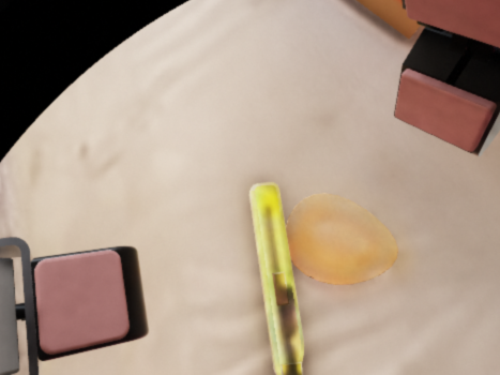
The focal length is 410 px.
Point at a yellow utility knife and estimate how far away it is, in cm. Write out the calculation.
Pixel: (270, 253)
Edges: (261, 281), (293, 277)
Apparent span = √((293 − 261)² + (281 − 277)²) = 32 px
Actual span ≈ 1.5 cm
Distance from the camera = focal length × actual span / apparent span = 410 × 1.5 / 32 = 19.2 cm
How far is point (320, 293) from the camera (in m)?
0.202
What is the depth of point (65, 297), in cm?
9.7
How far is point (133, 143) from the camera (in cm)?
22.2
